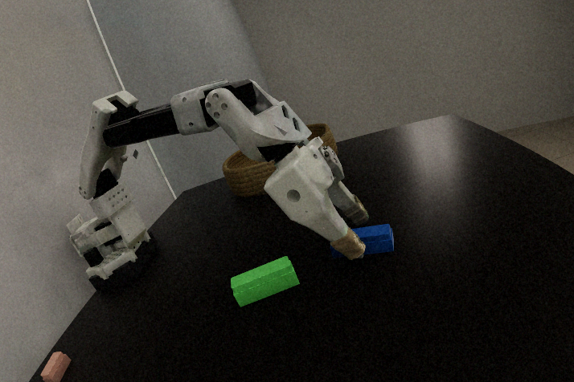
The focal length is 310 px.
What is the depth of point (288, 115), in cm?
24.0
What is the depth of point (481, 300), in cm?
16.8
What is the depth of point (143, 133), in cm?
25.0
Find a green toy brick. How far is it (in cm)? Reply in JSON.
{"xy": [271, 282], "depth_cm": 25.9}
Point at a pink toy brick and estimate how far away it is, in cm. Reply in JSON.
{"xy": [63, 361], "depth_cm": 26.6}
